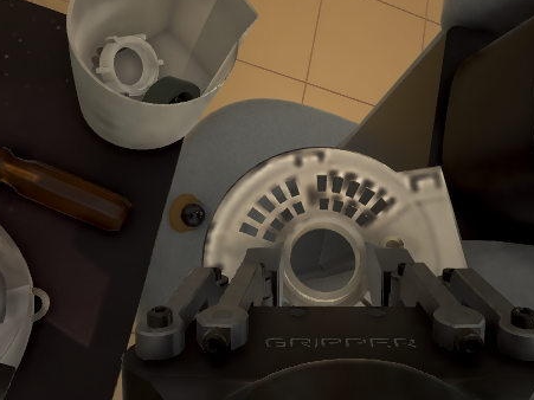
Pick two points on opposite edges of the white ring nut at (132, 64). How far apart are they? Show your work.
Physical size ≈ 4.4 cm
Edges: (100, 54), (158, 73)
Size in the image = √((158 − 100)² + (73 − 54)²) = 61 px
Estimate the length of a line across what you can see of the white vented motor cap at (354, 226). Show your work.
Physical size ≈ 11.0 cm
Edges: (208, 226), (457, 226)
Size in the image = 457 − 208 = 249 px
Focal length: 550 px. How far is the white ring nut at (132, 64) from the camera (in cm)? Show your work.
Depth = focal length × physical size / size in the image = 550 × 4.4 / 61 = 39.7 cm
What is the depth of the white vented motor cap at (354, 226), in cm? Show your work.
Depth = focal length × physical size / size in the image = 550 × 11.0 / 249 = 24.3 cm
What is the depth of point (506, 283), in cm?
27.7
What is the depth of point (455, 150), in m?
0.335
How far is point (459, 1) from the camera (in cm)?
38.3
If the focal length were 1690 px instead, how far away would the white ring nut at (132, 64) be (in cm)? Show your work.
Depth = focal length × physical size / size in the image = 1690 × 4.4 / 61 = 121.9 cm
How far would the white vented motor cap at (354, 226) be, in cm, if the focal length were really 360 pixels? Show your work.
Depth = focal length × physical size / size in the image = 360 × 11.0 / 249 = 15.9 cm
